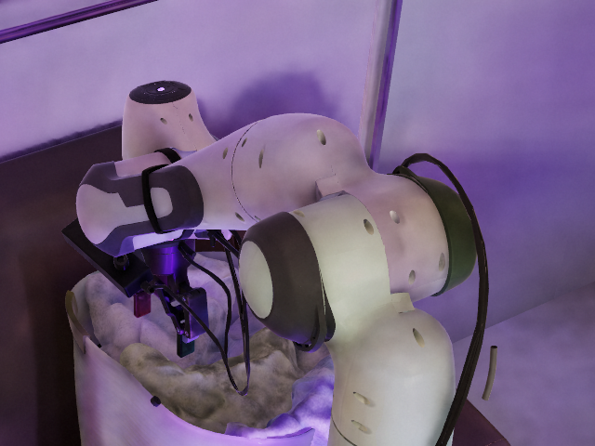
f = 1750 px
1. Say the depth of pixel x=137, y=439. [feet]
approximately 7.7 ft
2. Give the depth of pixel x=420, y=155 relative to the camera. [feet]
approximately 5.1 ft
3. Which lies at a shorter distance from the camera: pixel x=4, y=237 or pixel x=114, y=170?
pixel x=114, y=170
4. Depth reading at pixel x=108, y=287 (feet)?
approximately 8.2 ft
5. What is the distance between the camera and pixel x=196, y=308 (feet)?
approximately 6.6 ft
6. Pixel x=98, y=59 — depth (feet)?
approximately 8.5 ft
